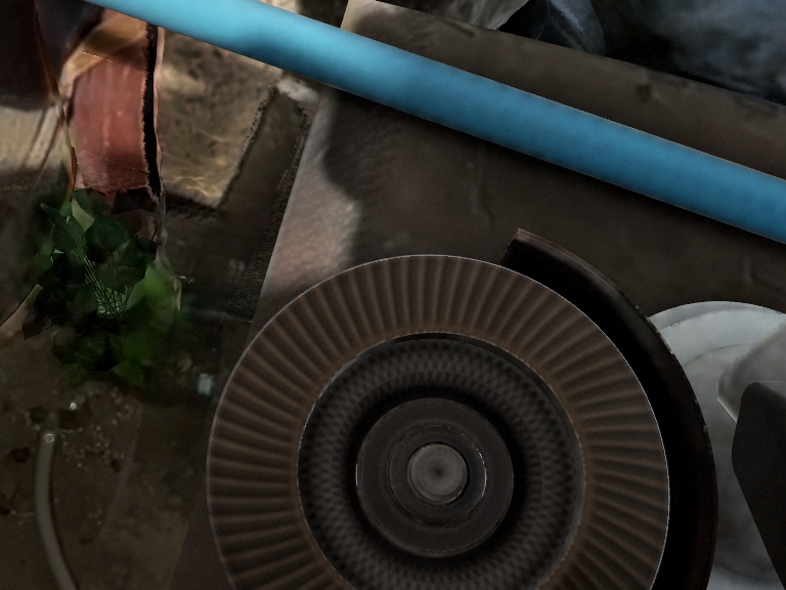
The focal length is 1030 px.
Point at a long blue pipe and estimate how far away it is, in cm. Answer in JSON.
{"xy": [475, 116], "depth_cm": 36.1}
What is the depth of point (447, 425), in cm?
25.9
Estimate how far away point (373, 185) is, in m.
0.372
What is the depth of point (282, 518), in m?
0.246
